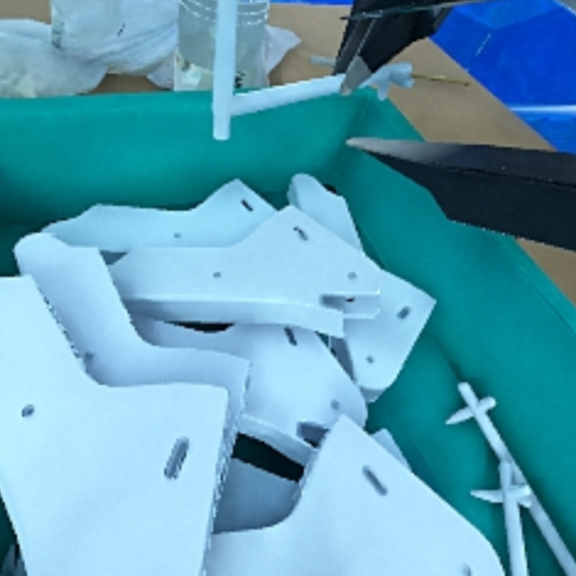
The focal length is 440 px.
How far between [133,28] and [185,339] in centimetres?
23.4

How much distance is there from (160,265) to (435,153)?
0.531ft

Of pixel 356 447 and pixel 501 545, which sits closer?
pixel 356 447

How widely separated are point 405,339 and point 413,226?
67 mm

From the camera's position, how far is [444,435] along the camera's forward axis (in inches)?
9.59

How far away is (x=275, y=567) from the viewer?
0.161 meters

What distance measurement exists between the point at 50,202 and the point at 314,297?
16.4 cm

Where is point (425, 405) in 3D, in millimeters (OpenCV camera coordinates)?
(71, 55, 249)

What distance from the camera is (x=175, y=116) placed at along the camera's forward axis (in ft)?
0.747

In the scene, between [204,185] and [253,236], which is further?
[204,185]

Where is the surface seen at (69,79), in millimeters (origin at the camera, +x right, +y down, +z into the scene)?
(-171, -167, 310)

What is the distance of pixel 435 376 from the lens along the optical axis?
0.260 metres

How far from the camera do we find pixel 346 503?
0.577ft

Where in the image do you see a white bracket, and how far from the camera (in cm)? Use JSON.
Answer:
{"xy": [72, 486], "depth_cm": 13.9}

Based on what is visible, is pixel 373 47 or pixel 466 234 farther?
pixel 466 234

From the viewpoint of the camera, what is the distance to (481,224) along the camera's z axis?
85 mm

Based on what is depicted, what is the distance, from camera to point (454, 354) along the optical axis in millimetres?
261

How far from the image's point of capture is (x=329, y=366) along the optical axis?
221mm
